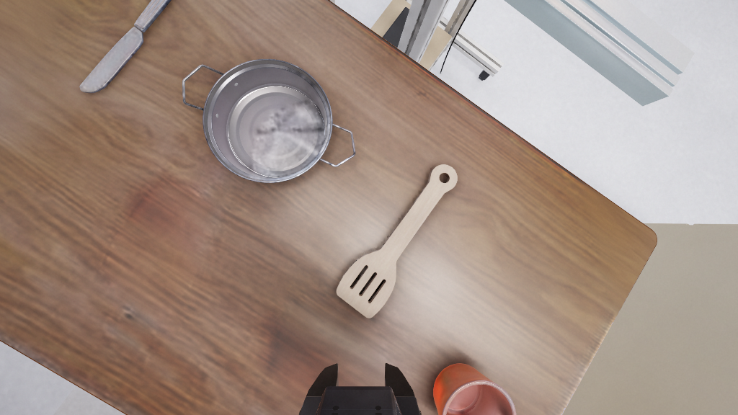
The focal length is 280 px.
Query: is the camera less than 60 centimeters away from the silver pot at pixel (254, 120)
Result: Yes.
Query: Looking at this photo, what's the depth of point (184, 1), in cm?
Result: 24.6 centimeters.
Query: Along the viewing direction, how far away is the slotted wooden utensil at pixel (398, 243), in cm?
Result: 24.5 centimeters.
Query: i need the depth for the silver knife at pixel (96, 79)
In cm, please.
Result: 23.3 centimeters.
Query: If you stretched a string from the slotted wooden utensil at pixel (398, 243) straight to the silver pot at pixel (254, 120), how long would it be, in cm?
Result: 16.8 centimeters.
Query: how far between point (150, 277) and the silver knife at pixel (96, 79)
In cm, please.
Result: 17.3 centimeters.
Query: How far is point (257, 366) from where the picture was taken, in cm?
Result: 23.7 centimeters.
Query: Camera-to-point (189, 13) range, in cm?
Result: 24.6 centimeters.
